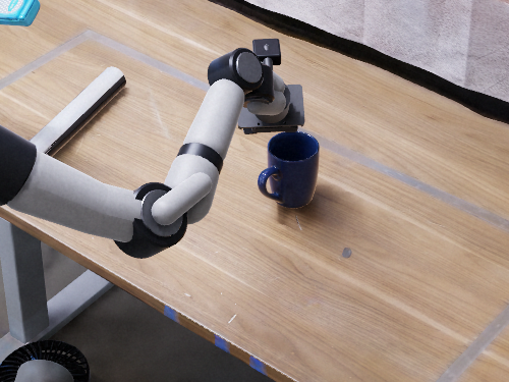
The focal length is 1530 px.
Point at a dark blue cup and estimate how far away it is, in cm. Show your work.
Pixel: (300, 153)
Edge pixels: (280, 205), (301, 131)
Apparent size = √((301 − 280)² + (205 − 131)²) = 77 px
Actual size ≈ 12.5 cm
Depth = focal length × actual size ÷ apparent size = 1530 × 12.5 ÷ 77 = 248.4 cm
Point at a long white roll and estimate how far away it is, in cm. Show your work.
Pixel: (79, 113)
Edge pixels: (70, 101), (88, 121)
Apparent size = √((88 − 70)² + (121 − 101)²) = 27 px
Actual size ≈ 4.6 cm
Depth = focal length × actual size ÷ apparent size = 1530 × 4.6 ÷ 27 = 260.7 cm
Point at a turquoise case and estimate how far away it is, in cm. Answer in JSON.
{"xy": [0, 4], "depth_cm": 241.1}
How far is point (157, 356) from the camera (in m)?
3.415
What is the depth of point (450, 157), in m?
2.598
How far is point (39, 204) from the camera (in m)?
1.891
